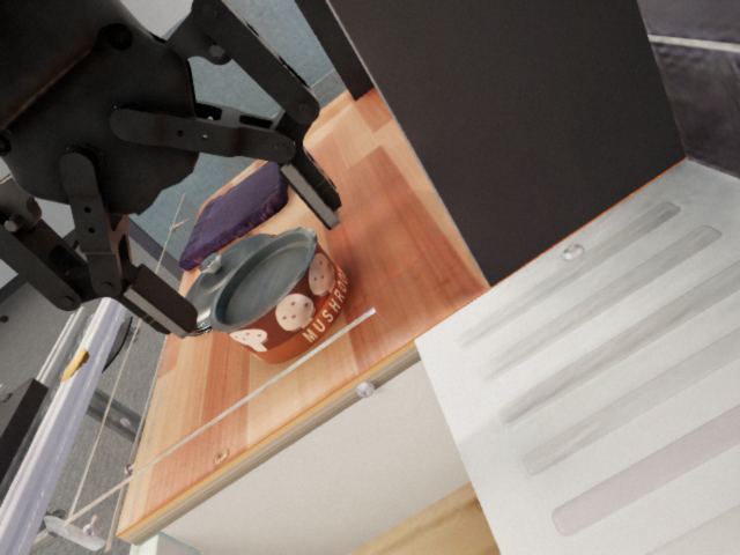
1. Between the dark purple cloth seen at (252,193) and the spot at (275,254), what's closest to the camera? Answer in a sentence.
Between the dark purple cloth seen at (252,193) and the spot at (275,254), the one closer to the camera is the spot at (275,254).
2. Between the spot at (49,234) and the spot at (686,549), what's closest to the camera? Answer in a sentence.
Between the spot at (49,234) and the spot at (686,549), the one closer to the camera is the spot at (686,549).
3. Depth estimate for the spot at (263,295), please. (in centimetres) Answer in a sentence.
From the lens, the spot at (263,295) is about 24.8 cm away.
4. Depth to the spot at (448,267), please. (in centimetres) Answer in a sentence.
The camera sees the spot at (448,267) at a depth of 22.0 cm.
